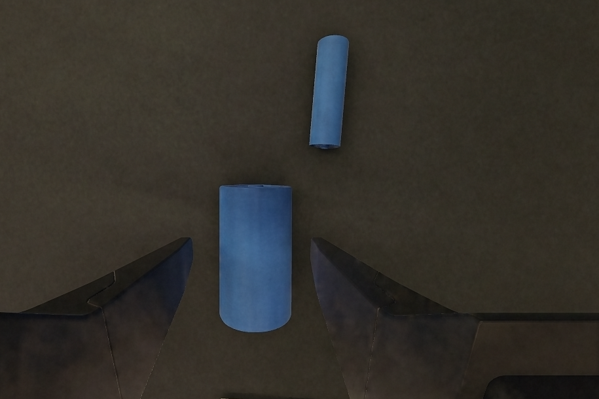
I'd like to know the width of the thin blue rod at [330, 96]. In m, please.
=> 0.014 meters
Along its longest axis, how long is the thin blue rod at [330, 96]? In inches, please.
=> 2.0 inches
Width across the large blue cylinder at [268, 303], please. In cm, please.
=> 3.1 centimeters
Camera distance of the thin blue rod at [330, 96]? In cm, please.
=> 11.6 centimeters
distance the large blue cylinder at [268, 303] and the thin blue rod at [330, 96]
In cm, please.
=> 9.3 centimeters
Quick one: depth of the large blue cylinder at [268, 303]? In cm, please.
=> 10.1 centimeters
